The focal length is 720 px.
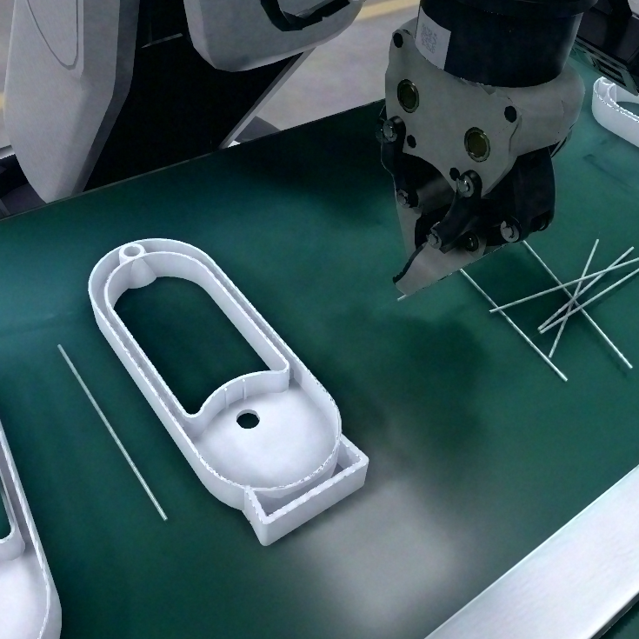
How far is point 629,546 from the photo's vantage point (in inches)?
11.33

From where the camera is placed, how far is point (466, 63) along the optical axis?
0.245m

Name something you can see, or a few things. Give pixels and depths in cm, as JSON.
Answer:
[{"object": "rod", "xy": [152, 496], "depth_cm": 29.2}, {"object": "white rail", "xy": [621, 529], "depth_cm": 29.3}]

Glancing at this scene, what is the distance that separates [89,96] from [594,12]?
39.2 centimetres

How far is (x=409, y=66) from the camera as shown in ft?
0.914

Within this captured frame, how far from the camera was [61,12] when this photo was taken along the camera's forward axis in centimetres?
51.9

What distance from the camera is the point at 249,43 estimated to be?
488 millimetres

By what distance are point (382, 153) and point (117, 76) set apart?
30.7 cm

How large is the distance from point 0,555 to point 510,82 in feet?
0.809

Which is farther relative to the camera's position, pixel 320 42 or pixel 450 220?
pixel 320 42

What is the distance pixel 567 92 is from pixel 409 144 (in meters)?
0.068

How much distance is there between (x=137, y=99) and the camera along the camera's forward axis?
79.8 centimetres

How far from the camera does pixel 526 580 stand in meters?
0.276

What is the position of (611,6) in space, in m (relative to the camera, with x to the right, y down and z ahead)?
(0.127, -0.136, 0.307)

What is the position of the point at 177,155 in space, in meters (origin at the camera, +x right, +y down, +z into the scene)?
(-0.168, -0.196, 0.870)

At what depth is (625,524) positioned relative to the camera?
11.59 inches

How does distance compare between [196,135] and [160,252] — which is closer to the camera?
[160,252]

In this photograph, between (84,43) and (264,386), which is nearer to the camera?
(264,386)
